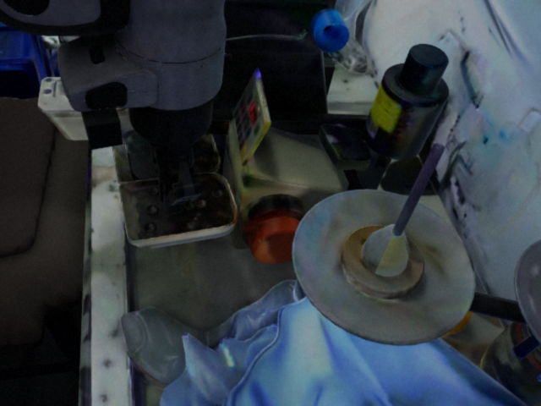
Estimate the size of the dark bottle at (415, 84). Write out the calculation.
Actual span ≈ 13.4 cm
Opposite edges: (381, 155), (435, 46)
Apparent span = √((435 − 381)² + (155 − 46)²) = 122 px
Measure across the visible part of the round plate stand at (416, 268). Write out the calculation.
Actual span ≈ 10.6 cm
Opposite edges: (415, 181), (417, 344)
Apparent span = √((417 − 415)² + (344 − 181)²) = 163 px
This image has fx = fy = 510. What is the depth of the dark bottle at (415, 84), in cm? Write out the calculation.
Depth = focal length × actual span ÷ apparent span = 510 × 13.4 ÷ 122 = 56.0 cm
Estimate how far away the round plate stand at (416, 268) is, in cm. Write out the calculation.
Depth = focal length × actual span ÷ apparent span = 510 × 10.6 ÷ 163 = 33.2 cm
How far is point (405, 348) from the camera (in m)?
0.469
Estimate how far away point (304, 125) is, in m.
0.660
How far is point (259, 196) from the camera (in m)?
0.607
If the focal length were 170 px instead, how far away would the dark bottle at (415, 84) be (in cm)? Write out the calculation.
Depth = focal length × actual span ÷ apparent span = 170 × 13.4 ÷ 122 = 18.7 cm
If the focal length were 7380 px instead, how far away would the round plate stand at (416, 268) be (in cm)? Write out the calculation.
Depth = focal length × actual span ÷ apparent span = 7380 × 10.6 ÷ 163 = 479.9 cm
